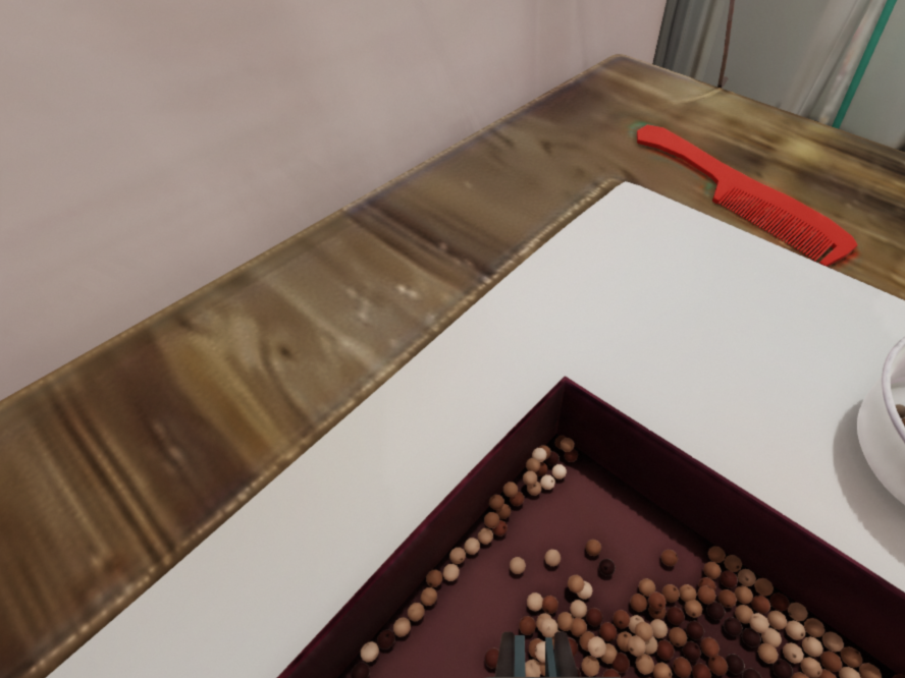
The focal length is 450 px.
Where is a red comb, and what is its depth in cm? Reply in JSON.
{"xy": [673, 144], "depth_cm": 43.4}
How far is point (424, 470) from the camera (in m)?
0.252
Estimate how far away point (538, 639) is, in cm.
20.0
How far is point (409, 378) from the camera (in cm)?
28.6
